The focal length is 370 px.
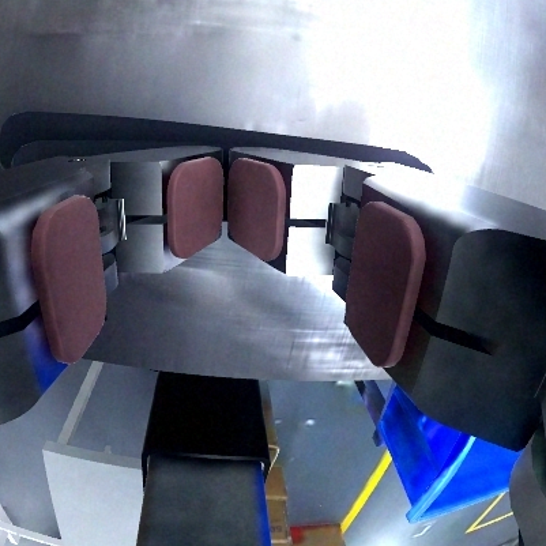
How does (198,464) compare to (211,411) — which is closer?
(198,464)

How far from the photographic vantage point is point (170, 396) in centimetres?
44.0

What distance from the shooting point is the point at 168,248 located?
0.347ft

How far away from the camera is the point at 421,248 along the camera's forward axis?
57 millimetres

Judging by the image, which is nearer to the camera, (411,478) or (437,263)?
(437,263)

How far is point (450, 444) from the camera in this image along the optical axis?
1.326 feet

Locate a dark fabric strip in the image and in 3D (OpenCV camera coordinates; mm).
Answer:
(81,127), at (-78, -57, 128)

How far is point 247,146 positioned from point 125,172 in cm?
6.0

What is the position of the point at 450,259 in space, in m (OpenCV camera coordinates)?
(0.026, -0.001, 0.051)

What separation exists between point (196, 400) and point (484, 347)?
0.44 meters

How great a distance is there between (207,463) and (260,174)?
0.36 m

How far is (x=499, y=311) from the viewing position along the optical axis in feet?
0.16

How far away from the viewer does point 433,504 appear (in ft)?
1.53

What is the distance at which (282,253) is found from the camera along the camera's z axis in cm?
11.0

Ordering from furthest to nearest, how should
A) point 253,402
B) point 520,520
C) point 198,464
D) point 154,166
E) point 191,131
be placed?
point 253,402 > point 198,464 > point 191,131 > point 154,166 > point 520,520

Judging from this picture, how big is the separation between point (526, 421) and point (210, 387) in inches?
18.02

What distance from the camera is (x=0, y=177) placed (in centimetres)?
6.0

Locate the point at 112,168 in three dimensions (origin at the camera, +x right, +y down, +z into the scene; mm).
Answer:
(-43, -28, 91)
